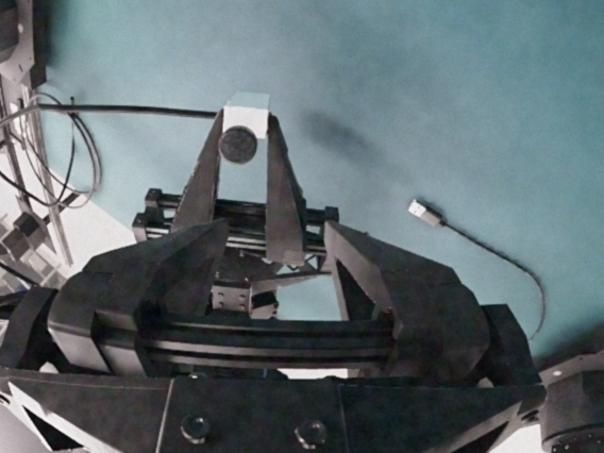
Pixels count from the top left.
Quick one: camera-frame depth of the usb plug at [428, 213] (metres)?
about 0.287 metres
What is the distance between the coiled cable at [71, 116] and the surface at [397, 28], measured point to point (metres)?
about 0.426 metres
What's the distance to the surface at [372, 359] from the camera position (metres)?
about 0.084 metres
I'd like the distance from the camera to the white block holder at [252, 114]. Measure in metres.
about 0.182 metres
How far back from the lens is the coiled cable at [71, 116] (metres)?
about 0.378 metres
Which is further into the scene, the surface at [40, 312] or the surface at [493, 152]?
the surface at [493, 152]
